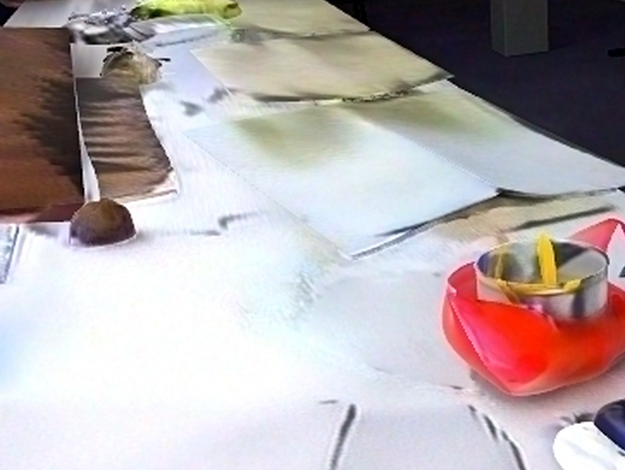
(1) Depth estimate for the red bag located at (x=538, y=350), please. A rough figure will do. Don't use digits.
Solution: one hundred eight centimetres
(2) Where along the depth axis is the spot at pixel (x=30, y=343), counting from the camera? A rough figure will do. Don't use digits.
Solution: one hundred thirty-eight centimetres
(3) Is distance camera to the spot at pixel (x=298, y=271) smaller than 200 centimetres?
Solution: yep
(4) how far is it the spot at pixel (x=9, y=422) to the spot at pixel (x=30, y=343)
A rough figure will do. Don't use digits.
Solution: twenty-one centimetres
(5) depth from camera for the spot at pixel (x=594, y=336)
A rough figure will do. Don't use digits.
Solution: one hundred thirteen centimetres
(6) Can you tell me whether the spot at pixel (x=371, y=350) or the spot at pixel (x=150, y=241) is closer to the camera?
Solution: the spot at pixel (x=371, y=350)
